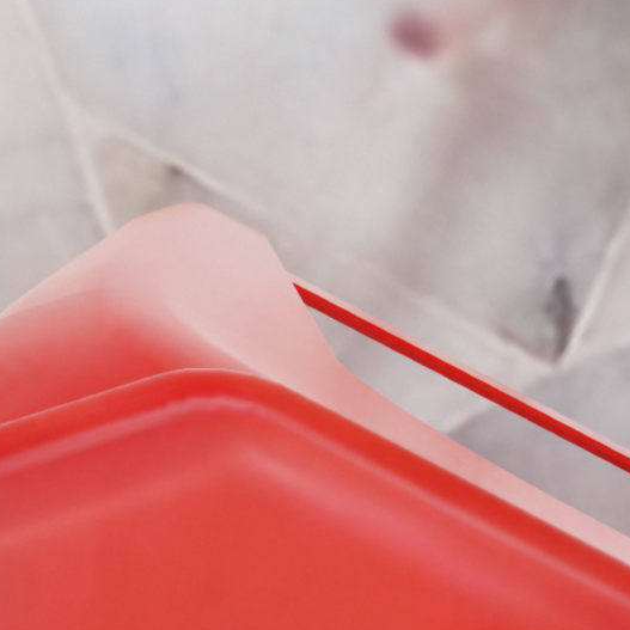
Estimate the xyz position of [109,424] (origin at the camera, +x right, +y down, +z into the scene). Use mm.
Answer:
(-25, 13, 156)

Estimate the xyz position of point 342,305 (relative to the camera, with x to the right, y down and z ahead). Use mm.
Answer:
(10, -3, 476)

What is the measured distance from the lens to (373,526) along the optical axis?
0.513ft

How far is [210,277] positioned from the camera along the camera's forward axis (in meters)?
0.280

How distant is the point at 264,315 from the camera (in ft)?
0.859

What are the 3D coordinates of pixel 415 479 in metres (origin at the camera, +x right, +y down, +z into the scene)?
(0.012, 0.020, 0.158)

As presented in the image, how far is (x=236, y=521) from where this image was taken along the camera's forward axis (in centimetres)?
15.6

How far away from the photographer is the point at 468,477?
0.169 metres

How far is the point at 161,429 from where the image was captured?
156 millimetres

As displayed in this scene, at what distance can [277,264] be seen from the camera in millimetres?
439

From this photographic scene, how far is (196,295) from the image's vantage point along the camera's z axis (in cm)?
23.3

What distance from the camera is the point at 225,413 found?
0.156 meters
